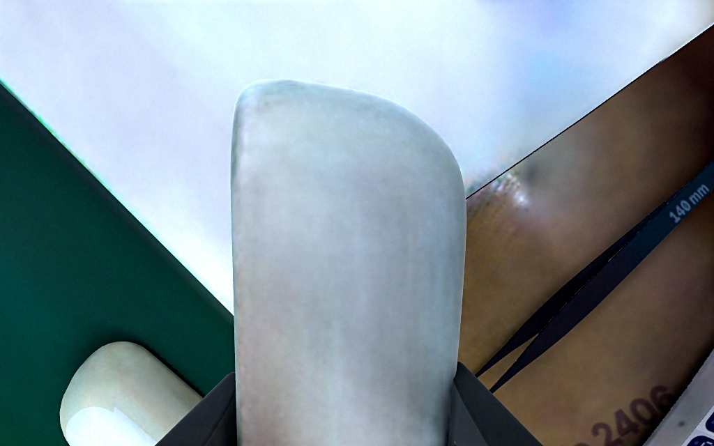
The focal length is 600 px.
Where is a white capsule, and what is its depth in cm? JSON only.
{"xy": [364, 302], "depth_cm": 8.7}
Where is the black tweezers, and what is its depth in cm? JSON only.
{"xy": [586, 297], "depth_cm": 21.5}
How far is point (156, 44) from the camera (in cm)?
20.1
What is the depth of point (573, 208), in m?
0.217
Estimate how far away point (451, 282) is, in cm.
9.2
